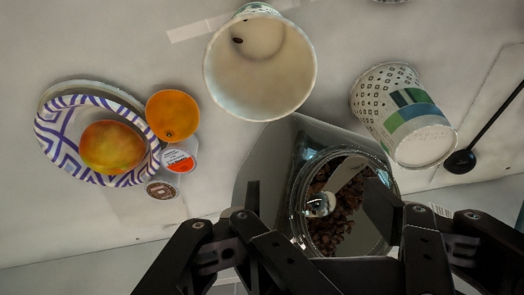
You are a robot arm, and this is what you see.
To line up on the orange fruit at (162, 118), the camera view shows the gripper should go up.
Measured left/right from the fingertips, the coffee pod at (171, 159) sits 14.9 cm to the left.
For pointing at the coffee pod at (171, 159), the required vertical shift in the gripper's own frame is down.
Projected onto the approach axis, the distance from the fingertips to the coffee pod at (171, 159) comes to 17.9 cm.
